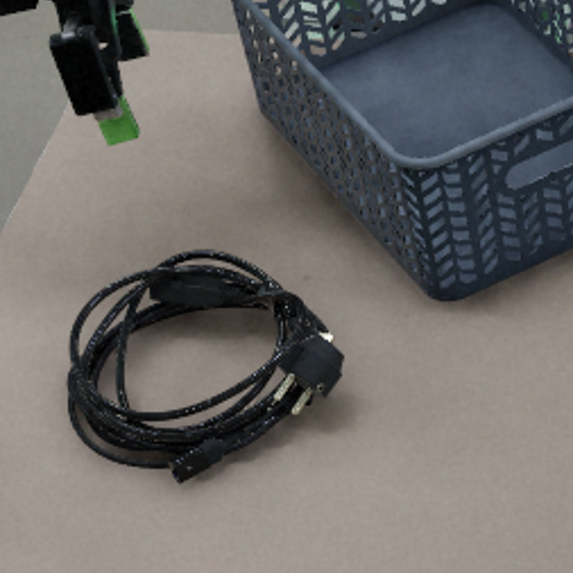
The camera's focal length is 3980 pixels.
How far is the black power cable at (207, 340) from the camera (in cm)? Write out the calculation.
True size ≈ 15.7 cm
Edge pixels: (75, 375), (305, 316)
Size in the image = sqrt((305 - 75)^2 + (375 - 316)^2) = 237 px
Distance = focal length * true size / size in the image = 3980 * 15.7 / 237 = 263.7 cm
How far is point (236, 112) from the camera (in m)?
2.85
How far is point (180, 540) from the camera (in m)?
2.52
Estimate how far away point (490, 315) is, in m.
2.64
